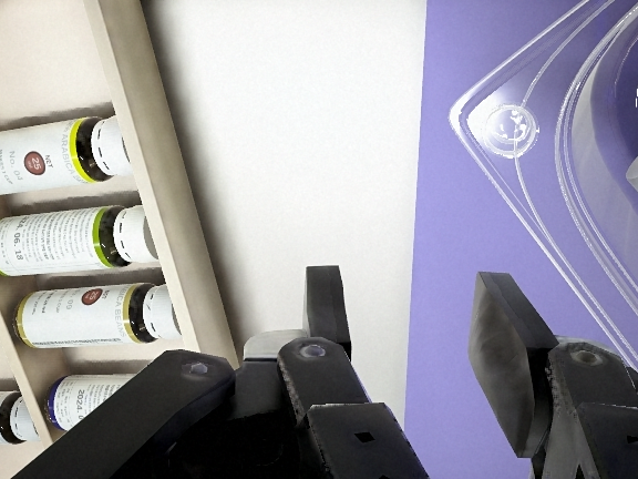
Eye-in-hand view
<question>Tell me the distance between the camera and the bottle located at (63,240). I need it in centimeters. No need to be exact.</question>
<answer>30</answer>
<question>Guess how far point (432,248) is from the lens. I need it in centimeters. No need to be exact.</question>
<answer>28</answer>
<question>Depth reading at point (208,282) (centimeters)? No need to be exact.</question>
<answer>31</answer>
<question>How far apart, point to point, are the bottle located at (63,240) and point (279,251) (centimeters)? No need to be exact.</question>
<answer>8</answer>
<question>What's the distance to point (32,213) from the camera position (centimeters)? No need to be exact.</question>
<answer>33</answer>
